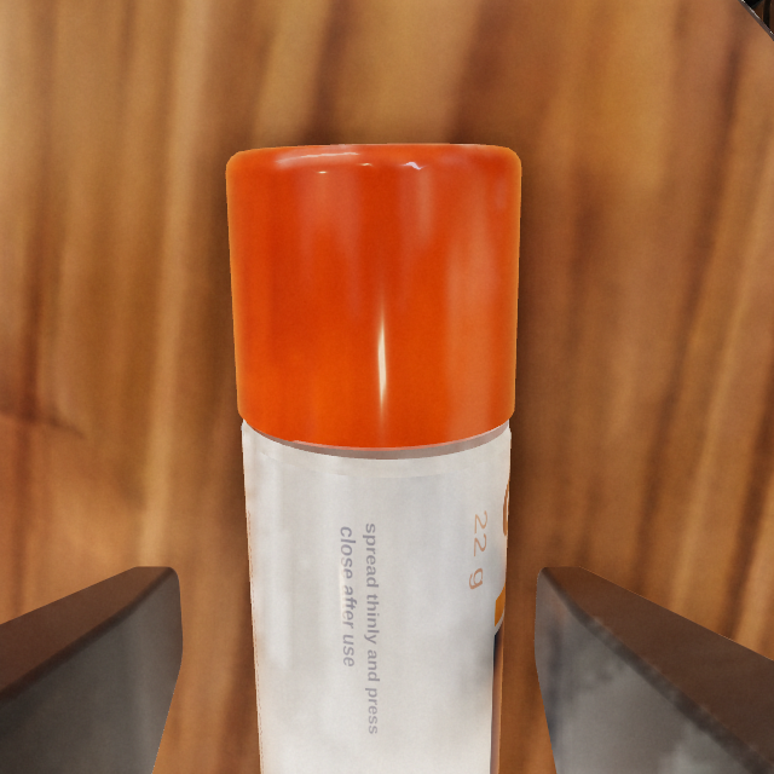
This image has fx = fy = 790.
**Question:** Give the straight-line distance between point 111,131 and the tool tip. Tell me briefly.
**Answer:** The fingertips are 59 millimeters from point 111,131.

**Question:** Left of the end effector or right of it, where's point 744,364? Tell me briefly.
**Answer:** right

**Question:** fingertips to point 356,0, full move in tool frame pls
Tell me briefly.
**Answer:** 0 millimeters to the left, 61 millimeters up and 12 millimeters forward.

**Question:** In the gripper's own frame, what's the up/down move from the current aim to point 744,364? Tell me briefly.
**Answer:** Should be 25 millimeters up.

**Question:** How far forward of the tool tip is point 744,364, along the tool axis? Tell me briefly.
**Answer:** Looks like 8 millimeters.

